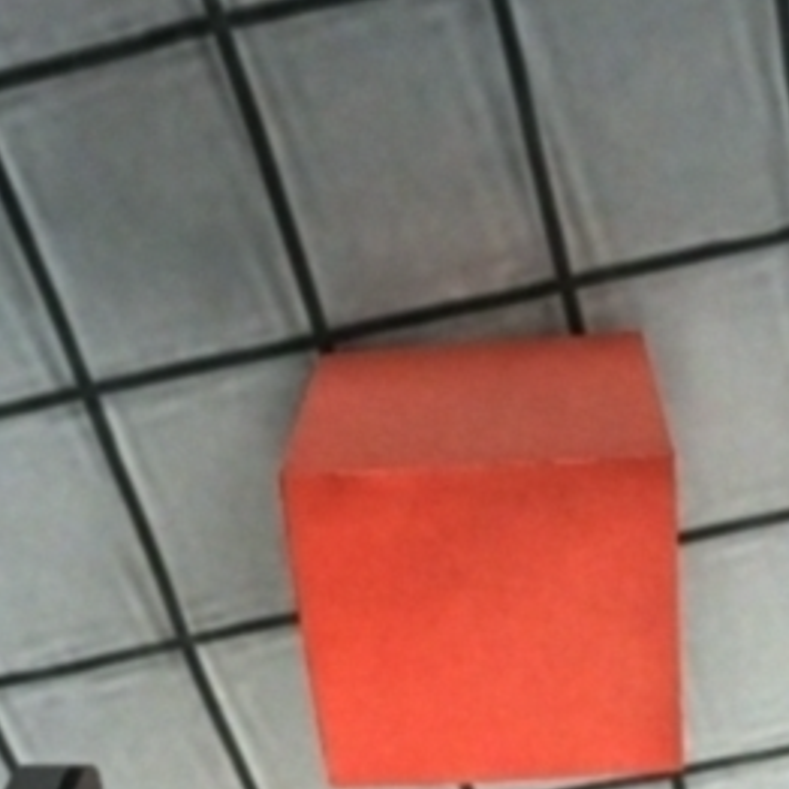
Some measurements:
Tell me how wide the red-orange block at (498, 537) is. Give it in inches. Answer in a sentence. The width across the red-orange block at (498, 537) works out to 2.0 inches.
